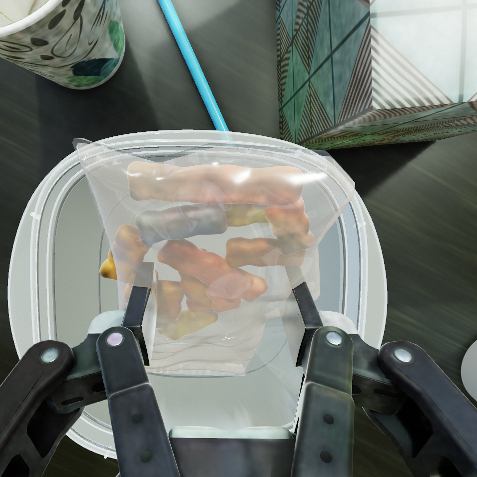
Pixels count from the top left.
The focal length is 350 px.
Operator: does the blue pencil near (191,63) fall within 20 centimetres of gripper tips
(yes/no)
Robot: Yes.
